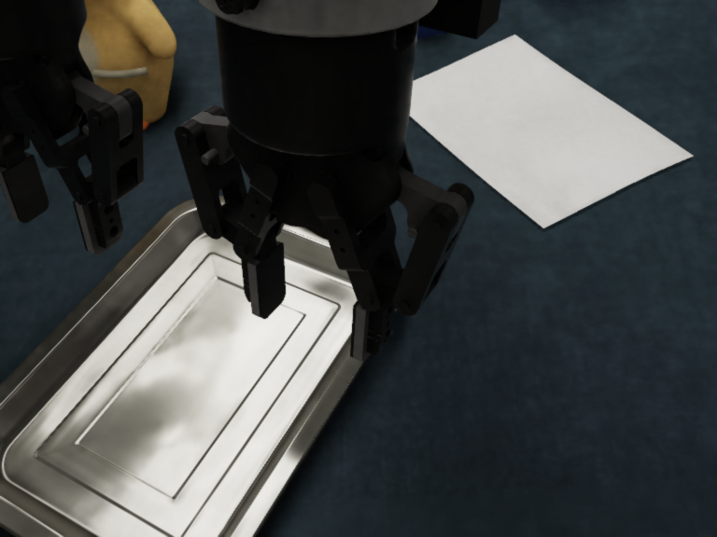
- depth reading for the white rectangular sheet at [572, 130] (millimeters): 586
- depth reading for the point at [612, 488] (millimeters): 398
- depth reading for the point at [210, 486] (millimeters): 408
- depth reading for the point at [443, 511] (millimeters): 394
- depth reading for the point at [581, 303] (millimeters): 479
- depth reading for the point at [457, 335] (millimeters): 468
